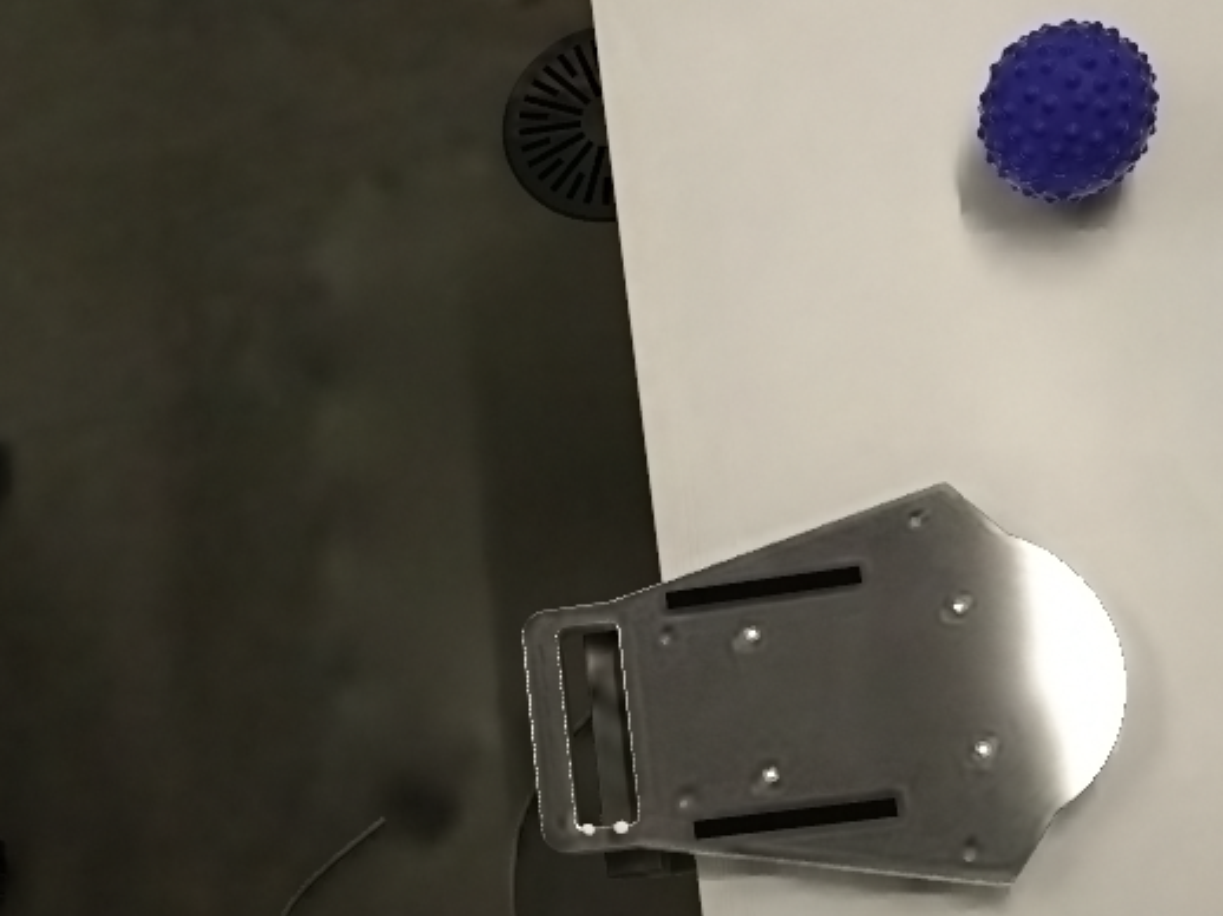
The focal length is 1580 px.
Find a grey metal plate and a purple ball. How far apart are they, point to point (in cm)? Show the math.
Grey metal plate: pixel (879, 666), depth ≈ 75.0 cm
Purple ball: pixel (1087, 97), depth ≈ 73.4 cm
Gap in the image plane ≈ 28.1 cm
Depth gap = 75.0 − 73.4 = 1.6 cm
Straight-line distance = √(gap in the image plane² + depth gap²) = √(28.1² + 1.6²) = 28.1 cm
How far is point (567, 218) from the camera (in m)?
1.553
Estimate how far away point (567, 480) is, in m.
1.491
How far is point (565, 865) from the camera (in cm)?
140.9
